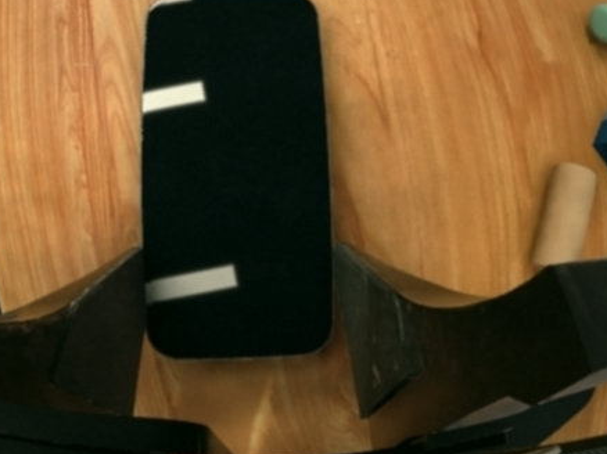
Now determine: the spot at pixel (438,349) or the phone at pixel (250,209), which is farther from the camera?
The phone at pixel (250,209).
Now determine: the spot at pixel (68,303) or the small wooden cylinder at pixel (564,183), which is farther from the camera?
The small wooden cylinder at pixel (564,183).
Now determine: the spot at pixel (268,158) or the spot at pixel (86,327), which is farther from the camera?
The spot at pixel (268,158).
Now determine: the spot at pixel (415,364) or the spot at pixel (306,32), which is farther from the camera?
The spot at pixel (306,32).
